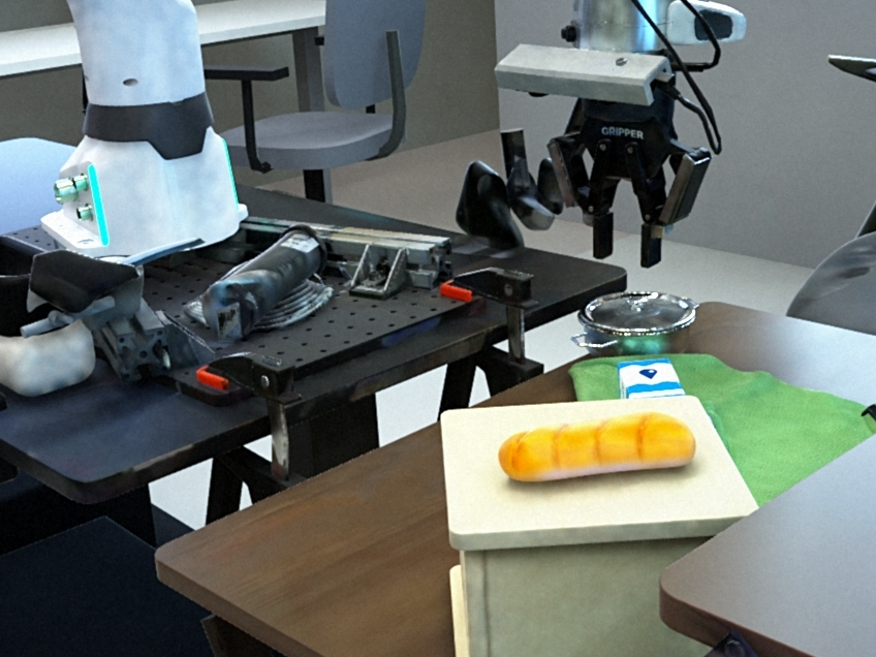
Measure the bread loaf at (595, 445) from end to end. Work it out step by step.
Physical size ≈ 10.0 cm
Edges: (497, 456), (694, 435)
Size in the image = √((694 − 497)² + (456 − 435)²) = 198 px
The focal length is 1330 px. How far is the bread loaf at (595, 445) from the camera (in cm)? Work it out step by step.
Distance from the camera = focal length × physical size ÷ size in the image = 1330 × 10.0 ÷ 198 = 67.2 cm
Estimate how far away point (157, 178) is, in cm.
123.5
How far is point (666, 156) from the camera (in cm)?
107.1
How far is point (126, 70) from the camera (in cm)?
120.4
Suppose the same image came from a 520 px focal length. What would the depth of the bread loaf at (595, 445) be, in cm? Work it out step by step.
Distance from the camera = focal length × physical size ÷ size in the image = 520 × 10.0 ÷ 198 = 26.3 cm
